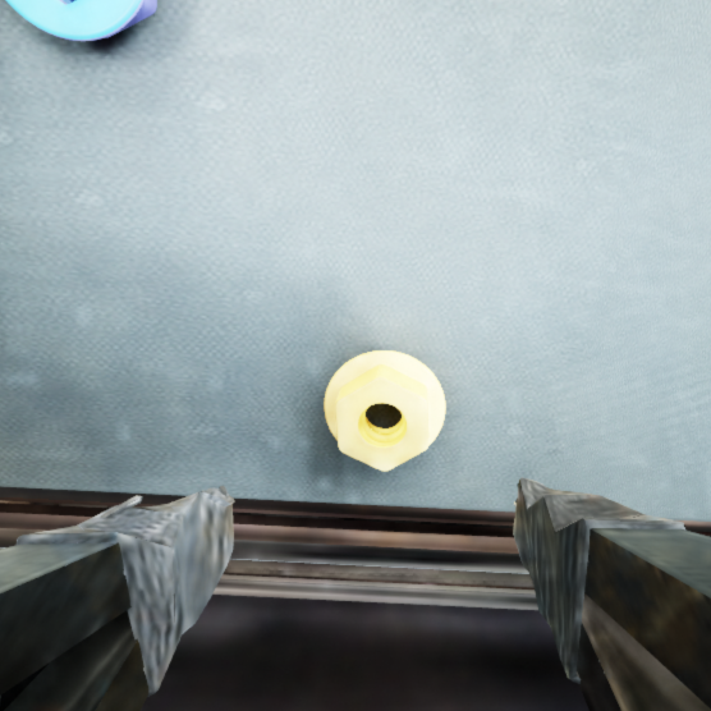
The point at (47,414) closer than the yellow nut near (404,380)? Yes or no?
No.

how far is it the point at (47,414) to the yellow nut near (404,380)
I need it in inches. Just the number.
4.2

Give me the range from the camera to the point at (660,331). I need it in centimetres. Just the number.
11.7

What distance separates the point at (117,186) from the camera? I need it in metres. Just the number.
0.125

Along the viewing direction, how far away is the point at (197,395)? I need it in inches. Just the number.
5.5

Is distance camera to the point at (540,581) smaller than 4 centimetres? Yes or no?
No.

